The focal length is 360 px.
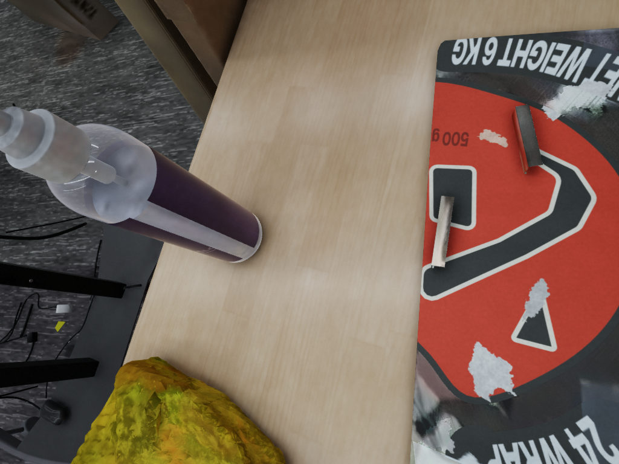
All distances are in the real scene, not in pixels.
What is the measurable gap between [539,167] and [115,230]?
4.516ft

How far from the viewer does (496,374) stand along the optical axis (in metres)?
0.220

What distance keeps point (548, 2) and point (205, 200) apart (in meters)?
0.291

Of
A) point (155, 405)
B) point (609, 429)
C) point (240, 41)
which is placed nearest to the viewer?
point (609, 429)

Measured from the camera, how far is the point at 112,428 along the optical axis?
9.90 inches

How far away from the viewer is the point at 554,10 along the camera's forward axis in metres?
0.268

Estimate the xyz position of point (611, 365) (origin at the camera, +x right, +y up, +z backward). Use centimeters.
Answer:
(17.1, -7.5, -20.5)

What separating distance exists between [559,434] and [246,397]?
19.9cm

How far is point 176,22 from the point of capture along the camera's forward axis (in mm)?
316

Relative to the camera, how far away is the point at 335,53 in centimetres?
31.7

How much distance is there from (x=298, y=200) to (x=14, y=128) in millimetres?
190

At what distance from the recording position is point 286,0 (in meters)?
0.348

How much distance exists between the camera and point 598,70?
0.801 feet

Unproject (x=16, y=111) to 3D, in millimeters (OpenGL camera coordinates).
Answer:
(-108, 44, -133)

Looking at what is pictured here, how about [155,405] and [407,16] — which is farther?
[407,16]

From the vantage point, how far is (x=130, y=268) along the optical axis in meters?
1.245

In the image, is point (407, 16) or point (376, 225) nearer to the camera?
point (376, 225)
